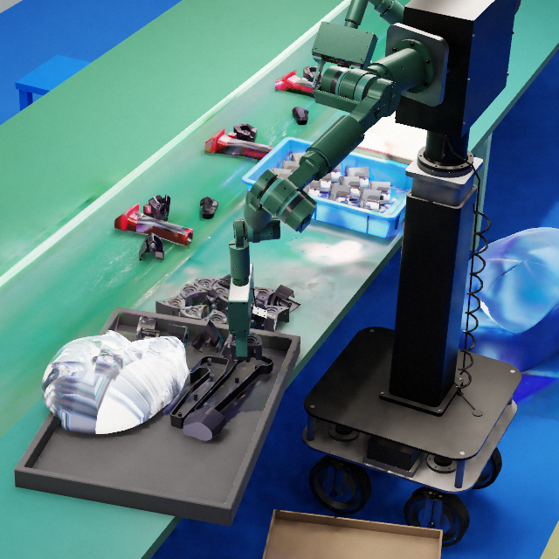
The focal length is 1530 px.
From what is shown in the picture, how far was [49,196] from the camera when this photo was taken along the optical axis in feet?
13.75

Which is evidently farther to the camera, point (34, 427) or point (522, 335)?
point (522, 335)

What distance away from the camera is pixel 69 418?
10.654 ft

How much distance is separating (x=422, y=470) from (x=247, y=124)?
1.20 metres

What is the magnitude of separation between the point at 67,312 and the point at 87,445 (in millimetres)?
539

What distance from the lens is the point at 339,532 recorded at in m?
3.60

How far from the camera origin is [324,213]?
13.472ft

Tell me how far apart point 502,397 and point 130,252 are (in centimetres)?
104.3

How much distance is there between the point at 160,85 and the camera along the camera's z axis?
190.03 inches

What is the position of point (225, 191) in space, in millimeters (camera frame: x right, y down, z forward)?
(-149, -243, 4248)

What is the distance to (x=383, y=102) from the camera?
312.5 centimetres

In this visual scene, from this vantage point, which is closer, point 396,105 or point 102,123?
point 396,105

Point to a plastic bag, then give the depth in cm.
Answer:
[141, 377], 327.5 cm

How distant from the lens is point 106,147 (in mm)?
4451

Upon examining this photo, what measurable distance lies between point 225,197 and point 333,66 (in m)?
1.06

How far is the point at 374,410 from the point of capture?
3.95 m

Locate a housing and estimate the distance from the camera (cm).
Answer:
[279,299], 372.7 cm

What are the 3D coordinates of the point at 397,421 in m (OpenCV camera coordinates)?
(0.302, 0.363, 3.915)

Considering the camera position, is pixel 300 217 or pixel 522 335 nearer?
pixel 300 217
